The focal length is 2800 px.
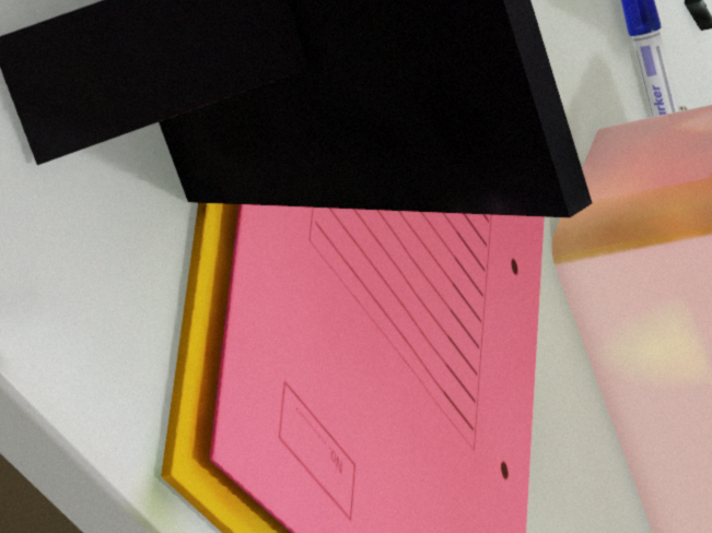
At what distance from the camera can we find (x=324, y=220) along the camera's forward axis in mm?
1021

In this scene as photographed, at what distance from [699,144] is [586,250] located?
86mm

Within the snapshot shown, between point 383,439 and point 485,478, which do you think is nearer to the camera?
point 383,439

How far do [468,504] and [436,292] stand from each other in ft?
0.277

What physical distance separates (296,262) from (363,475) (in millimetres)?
82

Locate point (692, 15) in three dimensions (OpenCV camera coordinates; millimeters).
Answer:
(188, -140, 1555)

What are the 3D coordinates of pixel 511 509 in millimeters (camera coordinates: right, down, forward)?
(63, 99, 1137)

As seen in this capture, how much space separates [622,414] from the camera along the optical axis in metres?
1.305

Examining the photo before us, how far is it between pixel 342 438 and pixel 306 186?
135 mm

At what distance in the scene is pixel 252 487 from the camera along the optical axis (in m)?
0.929

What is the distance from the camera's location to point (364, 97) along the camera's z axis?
0.855 meters

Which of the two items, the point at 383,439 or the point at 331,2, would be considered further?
the point at 383,439

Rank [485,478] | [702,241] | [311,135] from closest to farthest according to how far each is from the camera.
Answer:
[311,135] < [485,478] < [702,241]

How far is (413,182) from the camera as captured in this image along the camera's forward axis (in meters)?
0.856

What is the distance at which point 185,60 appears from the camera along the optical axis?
2.816 feet

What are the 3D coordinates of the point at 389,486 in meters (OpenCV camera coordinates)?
(0.012, 0.081, 1.031)

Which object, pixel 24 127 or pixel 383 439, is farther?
pixel 383 439

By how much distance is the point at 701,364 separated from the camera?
1.279m

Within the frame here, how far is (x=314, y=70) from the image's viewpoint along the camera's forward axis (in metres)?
0.868

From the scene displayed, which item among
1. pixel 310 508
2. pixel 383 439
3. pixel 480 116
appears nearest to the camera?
pixel 480 116

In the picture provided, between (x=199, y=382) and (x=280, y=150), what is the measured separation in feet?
0.274

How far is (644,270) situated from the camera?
4.145 feet

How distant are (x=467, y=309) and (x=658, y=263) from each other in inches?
6.16
